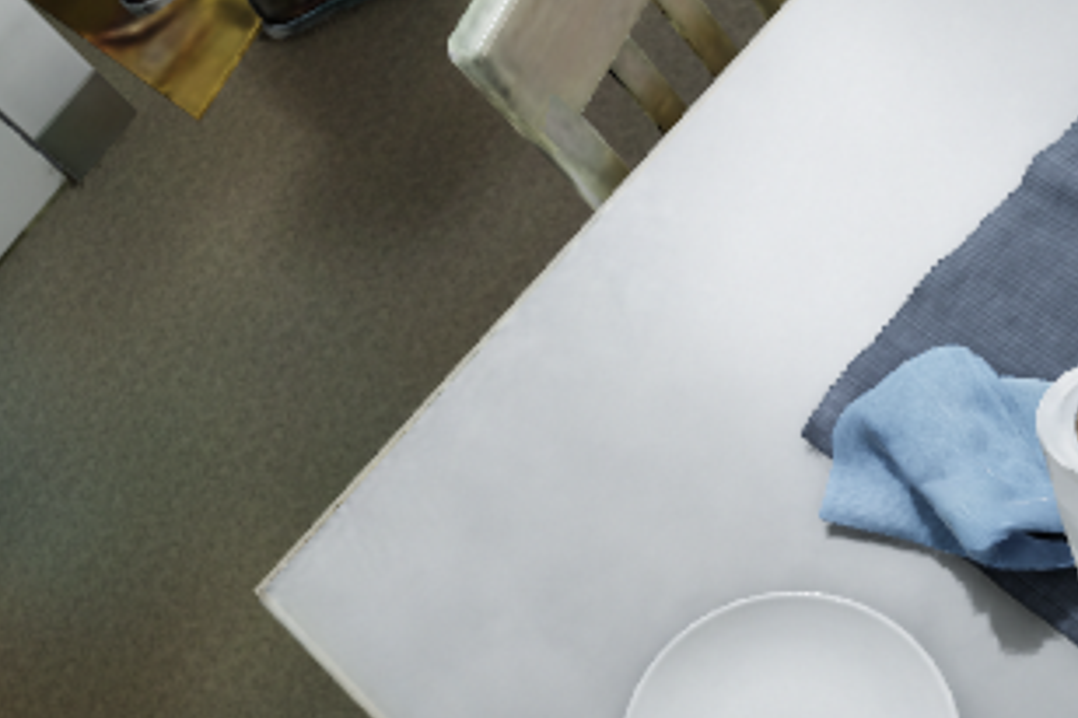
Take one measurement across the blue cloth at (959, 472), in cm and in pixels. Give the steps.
Physical size ≈ 11.2 cm
Opposite edges: (938, 549), (989, 364)
Apparent size = √((989 − 938)² + (549 − 364)²) = 192 px
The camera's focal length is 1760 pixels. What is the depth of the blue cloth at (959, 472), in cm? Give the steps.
Depth = focal length × physical size ÷ apparent size = 1760 × 11.2 ÷ 192 = 102.7 cm
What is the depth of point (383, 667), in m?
1.17
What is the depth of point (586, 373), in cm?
117.3
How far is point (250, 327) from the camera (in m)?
2.29
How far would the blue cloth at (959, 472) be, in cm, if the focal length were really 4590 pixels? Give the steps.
Depth = focal length × physical size ÷ apparent size = 4590 × 11.2 ÷ 192 = 267.8 cm
